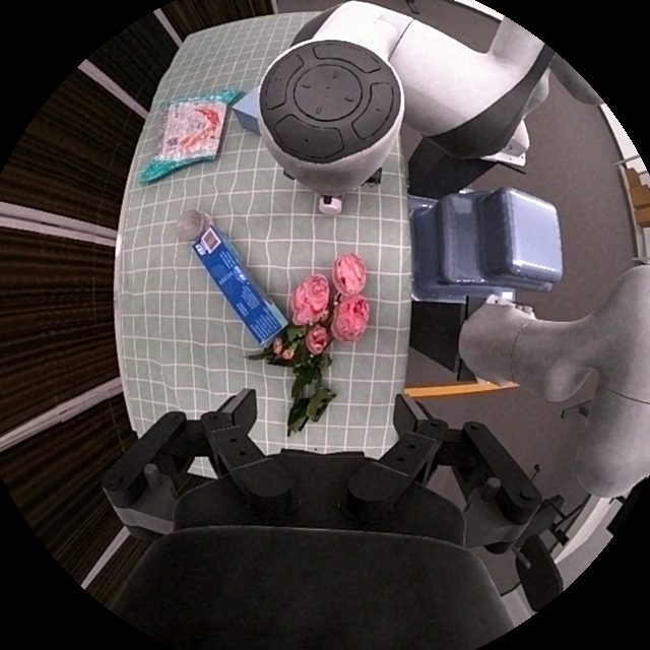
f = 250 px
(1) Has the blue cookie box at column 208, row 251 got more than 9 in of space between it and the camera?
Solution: Yes.
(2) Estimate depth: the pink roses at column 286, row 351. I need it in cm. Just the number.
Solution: 38
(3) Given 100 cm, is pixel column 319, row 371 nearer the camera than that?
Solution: Yes.
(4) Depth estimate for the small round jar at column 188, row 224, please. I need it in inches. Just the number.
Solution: 15
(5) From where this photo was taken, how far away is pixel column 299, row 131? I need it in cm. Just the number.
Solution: 9
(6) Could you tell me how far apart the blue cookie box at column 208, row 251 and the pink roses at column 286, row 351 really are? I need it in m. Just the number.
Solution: 0.21
